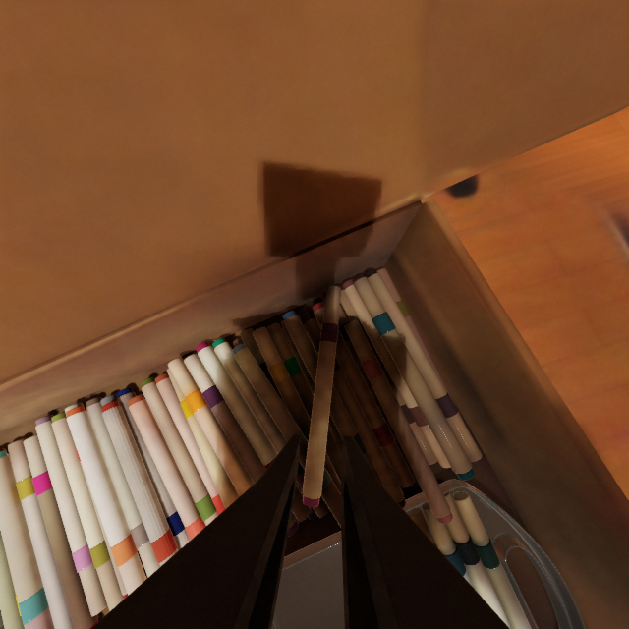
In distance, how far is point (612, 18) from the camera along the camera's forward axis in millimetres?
69

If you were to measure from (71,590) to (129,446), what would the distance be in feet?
0.292

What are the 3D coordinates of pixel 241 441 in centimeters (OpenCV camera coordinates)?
(-4.6, 8.0, 15.8)

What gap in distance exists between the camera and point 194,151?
76mm

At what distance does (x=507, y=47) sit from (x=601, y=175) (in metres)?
1.050

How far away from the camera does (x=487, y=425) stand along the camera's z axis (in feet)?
0.478

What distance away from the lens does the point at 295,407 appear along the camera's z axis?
160mm

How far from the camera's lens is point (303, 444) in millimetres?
150

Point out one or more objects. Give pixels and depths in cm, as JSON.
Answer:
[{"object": "marker", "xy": [317, 428], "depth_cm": 14.2}]

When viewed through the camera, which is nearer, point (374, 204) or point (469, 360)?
point (374, 204)

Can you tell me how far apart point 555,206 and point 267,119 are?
963mm

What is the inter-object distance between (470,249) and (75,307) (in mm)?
804

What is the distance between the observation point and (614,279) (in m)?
0.658

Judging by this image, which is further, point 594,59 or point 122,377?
point 122,377

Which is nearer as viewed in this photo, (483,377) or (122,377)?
(483,377)

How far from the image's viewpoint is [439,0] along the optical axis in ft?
0.219

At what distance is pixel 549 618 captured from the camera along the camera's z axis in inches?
5.98

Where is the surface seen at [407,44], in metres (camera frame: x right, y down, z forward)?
(0.027, -0.077, 0.072)
